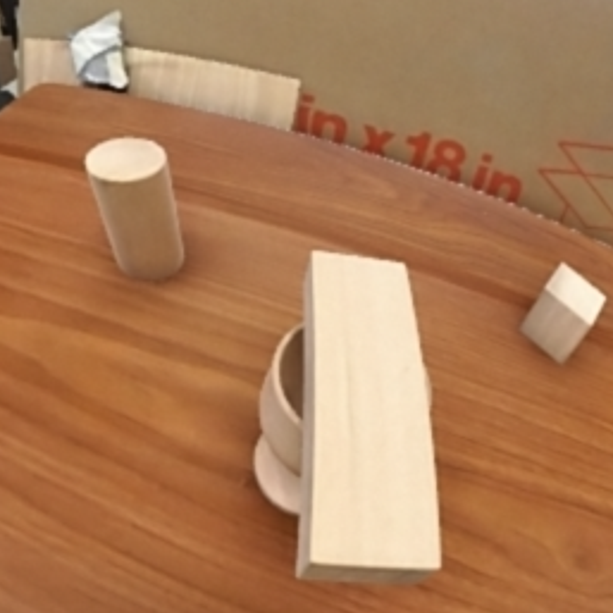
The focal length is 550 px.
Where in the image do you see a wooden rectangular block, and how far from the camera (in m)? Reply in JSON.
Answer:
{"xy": [394, 514], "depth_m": 0.112}

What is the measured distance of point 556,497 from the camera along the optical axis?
206mm

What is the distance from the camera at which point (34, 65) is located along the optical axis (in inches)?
14.34

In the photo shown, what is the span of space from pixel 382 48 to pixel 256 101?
9.3 centimetres

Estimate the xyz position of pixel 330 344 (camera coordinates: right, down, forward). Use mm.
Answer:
(6, 9, 139)

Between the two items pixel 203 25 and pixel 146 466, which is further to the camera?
pixel 203 25

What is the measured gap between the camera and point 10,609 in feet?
0.44

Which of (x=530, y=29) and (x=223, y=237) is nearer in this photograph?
(x=223, y=237)

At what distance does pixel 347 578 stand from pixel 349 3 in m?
0.32

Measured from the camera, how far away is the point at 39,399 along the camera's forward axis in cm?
18.8

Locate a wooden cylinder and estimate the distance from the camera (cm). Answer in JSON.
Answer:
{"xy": [144, 225], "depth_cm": 20.8}

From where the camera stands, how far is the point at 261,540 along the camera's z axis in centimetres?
17.2

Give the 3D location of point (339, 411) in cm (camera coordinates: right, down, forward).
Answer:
(0.8, 2.4, 12.6)

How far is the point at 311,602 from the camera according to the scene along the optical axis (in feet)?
0.53

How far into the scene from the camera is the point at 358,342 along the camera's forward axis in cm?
14.1

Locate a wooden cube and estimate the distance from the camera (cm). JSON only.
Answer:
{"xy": [564, 299], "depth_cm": 24.0}

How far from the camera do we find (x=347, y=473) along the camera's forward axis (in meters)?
0.12

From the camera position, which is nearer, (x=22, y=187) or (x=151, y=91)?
(x=22, y=187)

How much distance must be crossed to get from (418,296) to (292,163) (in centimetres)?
11.5
